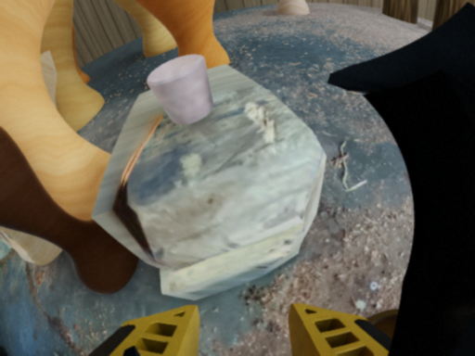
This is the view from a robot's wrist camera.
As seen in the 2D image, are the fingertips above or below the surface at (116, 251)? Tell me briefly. In the 2D image, the fingertips are below the surface at (116, 251).
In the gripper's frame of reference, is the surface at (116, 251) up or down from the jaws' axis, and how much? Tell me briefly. Go 10.6 cm down.
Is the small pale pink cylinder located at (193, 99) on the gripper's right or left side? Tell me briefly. Confirmed: left.
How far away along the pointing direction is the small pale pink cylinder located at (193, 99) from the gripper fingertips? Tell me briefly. Estimated 12.0 cm.
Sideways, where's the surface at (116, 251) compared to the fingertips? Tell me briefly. Best guess: 20.7 cm left.
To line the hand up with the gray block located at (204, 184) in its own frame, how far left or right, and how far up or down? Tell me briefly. Go 2.9 cm left and 4.3 cm up.
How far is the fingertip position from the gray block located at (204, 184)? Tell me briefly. Estimated at 9.6 cm.
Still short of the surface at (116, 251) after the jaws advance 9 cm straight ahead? Yes
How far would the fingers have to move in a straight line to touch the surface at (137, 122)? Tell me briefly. The gap is 22.8 cm.
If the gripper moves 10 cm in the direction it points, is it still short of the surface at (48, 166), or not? Yes
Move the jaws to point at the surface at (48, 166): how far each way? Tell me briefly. Approximately 32.8 cm left and 4.4 cm up.
